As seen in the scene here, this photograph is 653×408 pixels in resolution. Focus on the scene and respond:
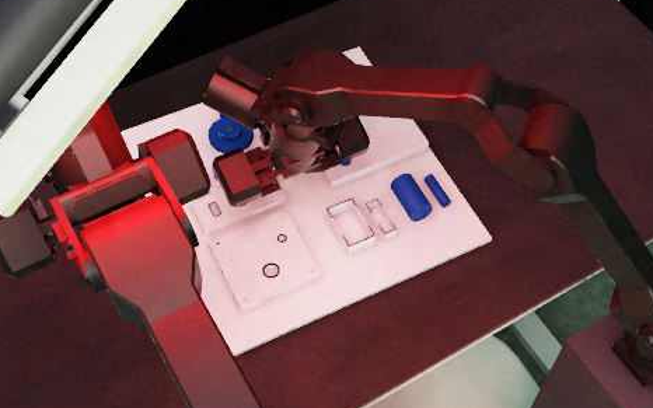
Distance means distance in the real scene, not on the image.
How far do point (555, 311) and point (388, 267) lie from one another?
1055mm

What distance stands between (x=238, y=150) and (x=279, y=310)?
0.202m

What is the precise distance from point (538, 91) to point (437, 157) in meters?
0.393

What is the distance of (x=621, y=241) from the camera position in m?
0.842

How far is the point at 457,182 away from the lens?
1.165 metres

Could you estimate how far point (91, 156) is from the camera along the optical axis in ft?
1.974

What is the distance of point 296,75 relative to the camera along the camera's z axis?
860 millimetres

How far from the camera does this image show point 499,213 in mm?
1135

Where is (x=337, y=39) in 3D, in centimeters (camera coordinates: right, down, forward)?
(1.7, -25.1, 131.9)

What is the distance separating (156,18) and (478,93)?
14.39 inches

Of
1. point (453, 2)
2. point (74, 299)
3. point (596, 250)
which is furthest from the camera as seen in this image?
point (453, 2)

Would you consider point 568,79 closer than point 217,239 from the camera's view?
No

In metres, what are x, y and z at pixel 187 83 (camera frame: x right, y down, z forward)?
(-0.203, -0.176, 1.272)

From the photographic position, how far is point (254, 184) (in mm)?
1008

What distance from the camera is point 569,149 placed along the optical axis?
30.38 inches

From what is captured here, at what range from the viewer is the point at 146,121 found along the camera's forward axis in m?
1.232

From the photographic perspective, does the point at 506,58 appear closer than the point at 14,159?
No
